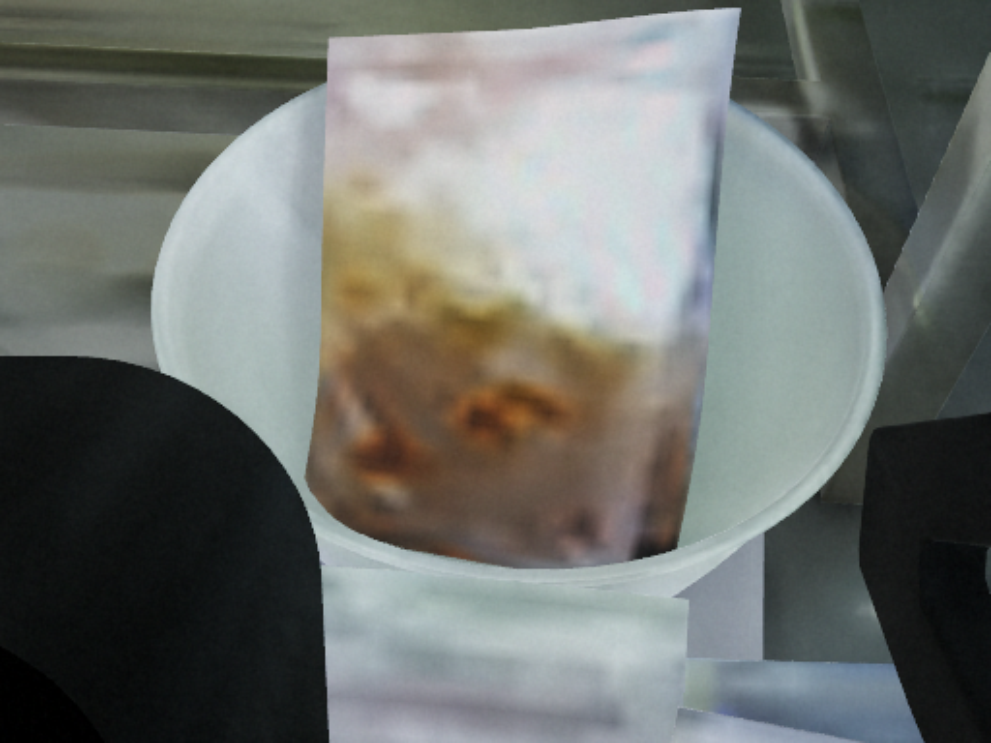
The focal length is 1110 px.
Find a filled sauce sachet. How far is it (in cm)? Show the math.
Location: (515, 161)
Edge pixels: (321, 271), (712, 293)
Apparent size = √((712 - 321)² + (293 - 271)²) = 392 px
Real size ≈ 6.6 cm
Distance = focal length × real size / apparent size = 1110 × 6.6 / 392 = 18.7 cm
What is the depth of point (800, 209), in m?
0.189
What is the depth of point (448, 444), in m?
0.190
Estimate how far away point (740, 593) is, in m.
0.214
